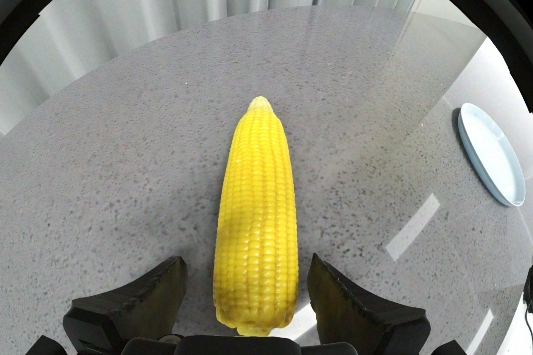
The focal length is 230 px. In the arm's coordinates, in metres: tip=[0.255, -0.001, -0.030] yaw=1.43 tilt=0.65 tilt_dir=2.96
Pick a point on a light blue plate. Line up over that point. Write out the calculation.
Light blue plate: pixel (485, 159)
Spot straight below the gripper: (247, 275)
Error right in the image ≈ 0.321 m
Error up in the image ≈ 0.128 m
Image right, in the arm's axes = (cos(yaw), sin(yaw)) = (cos(1.43), sin(1.43)) = (0.140, 0.990)
Image up, in the arm's axes = (-sin(yaw), cos(yaw)) = (-0.990, 0.140)
Move = error right × image right + error up × image up = 0.321 × (0.140, 0.990) + 0.128 × (-0.990, 0.140) = (-0.082, 0.336) m
New position = tip + move = (0.255, -0.001) + (-0.082, 0.336) = (0.173, 0.335) m
Distance to move = √((-0.082)² + 0.336²) = 0.346 m
Lined up already (within 0.02 m)? 0.346 ≥ 0.02, so no
